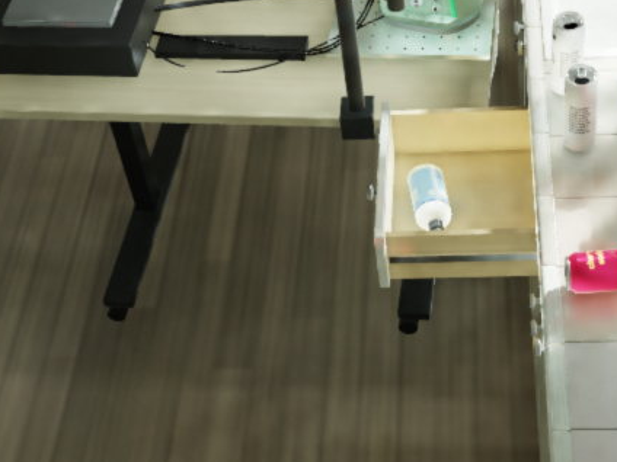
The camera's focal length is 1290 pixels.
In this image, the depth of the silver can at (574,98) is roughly 2.17 m.
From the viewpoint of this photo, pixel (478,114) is 2.48 m away.
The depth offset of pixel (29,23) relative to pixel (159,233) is -0.69 m.
